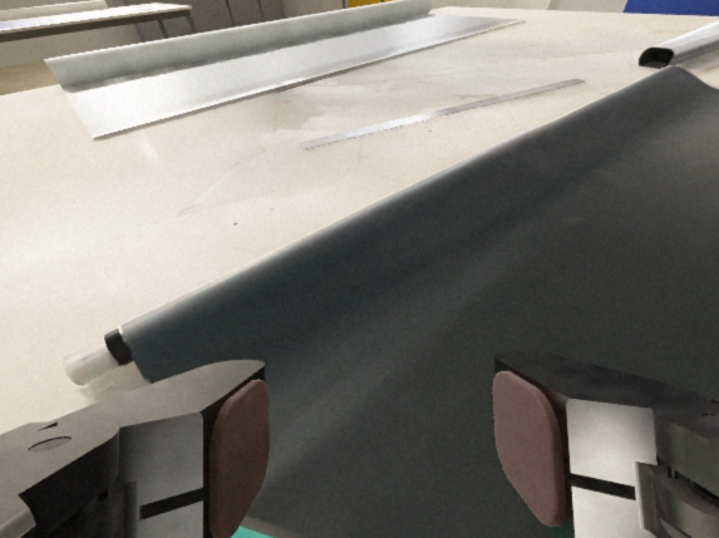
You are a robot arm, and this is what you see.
Input: So how far away from us is point (x=526, y=442) in this picture? Roughly is fine. Write numbers in words.
Output: eight centimetres
Input: So how far away from us is the long steel ruler at (x=412, y=121) in this picture? Roughly is fine. Write numbers in words.
Output: fifty-five centimetres
Input: So how far away from us is point (x=709, y=331) in this picture? Roughly is fine. Write numbers in words.
Output: twenty-two centimetres
Input: So how far away from us is point (x=436, y=289) in this picture? Roughly is fine. Write numbers in words.
Output: twenty-eight centimetres
